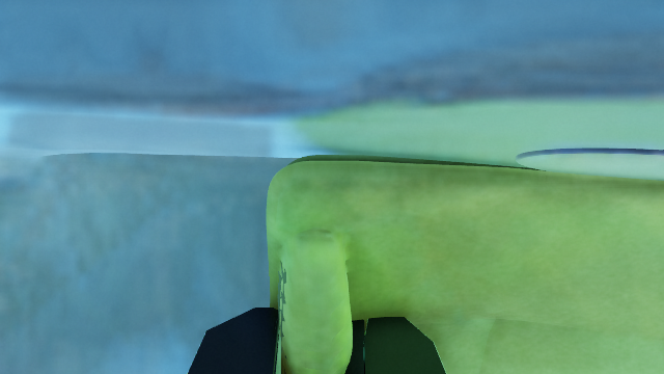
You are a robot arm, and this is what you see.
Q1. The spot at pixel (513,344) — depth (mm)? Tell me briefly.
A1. 129 mm, roughly.

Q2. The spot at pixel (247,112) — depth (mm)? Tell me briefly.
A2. 78 mm, roughly.

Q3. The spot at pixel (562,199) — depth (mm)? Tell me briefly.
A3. 103 mm, roughly.

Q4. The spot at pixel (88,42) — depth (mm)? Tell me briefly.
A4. 76 mm, roughly.

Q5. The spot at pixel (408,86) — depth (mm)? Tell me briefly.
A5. 61 mm, roughly.

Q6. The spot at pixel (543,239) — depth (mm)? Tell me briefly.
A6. 109 mm, roughly.

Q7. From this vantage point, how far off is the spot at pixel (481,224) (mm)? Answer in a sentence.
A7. It's about 107 mm away.

